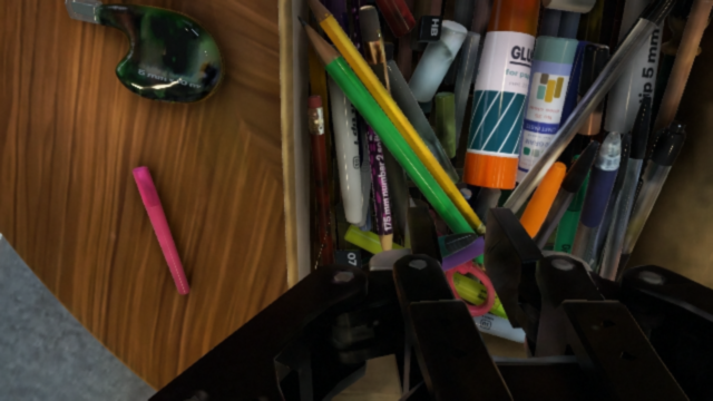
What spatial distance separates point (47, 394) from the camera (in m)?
0.964

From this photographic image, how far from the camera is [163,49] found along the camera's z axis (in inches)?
10.49

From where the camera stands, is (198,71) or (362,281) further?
(198,71)

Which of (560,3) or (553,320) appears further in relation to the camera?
(560,3)

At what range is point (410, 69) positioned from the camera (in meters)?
0.283

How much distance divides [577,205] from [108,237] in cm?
28.8

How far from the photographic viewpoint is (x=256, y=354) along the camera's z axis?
9.3 cm

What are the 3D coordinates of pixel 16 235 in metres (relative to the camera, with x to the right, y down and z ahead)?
(-0.221, 0.023, 0.329)

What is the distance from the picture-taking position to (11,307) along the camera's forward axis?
0.908 meters

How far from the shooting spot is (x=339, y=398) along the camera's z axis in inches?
10.18

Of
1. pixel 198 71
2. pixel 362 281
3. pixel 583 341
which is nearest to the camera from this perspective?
pixel 583 341

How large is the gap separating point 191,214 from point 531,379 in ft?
0.903

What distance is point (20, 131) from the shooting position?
0.987 feet

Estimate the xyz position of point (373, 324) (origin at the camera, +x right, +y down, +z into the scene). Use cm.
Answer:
(0.4, 3.0, 12.1)

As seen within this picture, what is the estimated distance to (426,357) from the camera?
0.086 meters

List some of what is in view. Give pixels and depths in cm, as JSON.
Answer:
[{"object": "black capped pen", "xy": [580, 164], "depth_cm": 24.2}, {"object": "glue stick", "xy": [507, 23], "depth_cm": 24.9}, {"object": "yellow pencil", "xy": [432, 164], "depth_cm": 25.2}]

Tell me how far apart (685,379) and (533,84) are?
0.173 m

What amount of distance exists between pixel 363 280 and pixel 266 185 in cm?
21.5
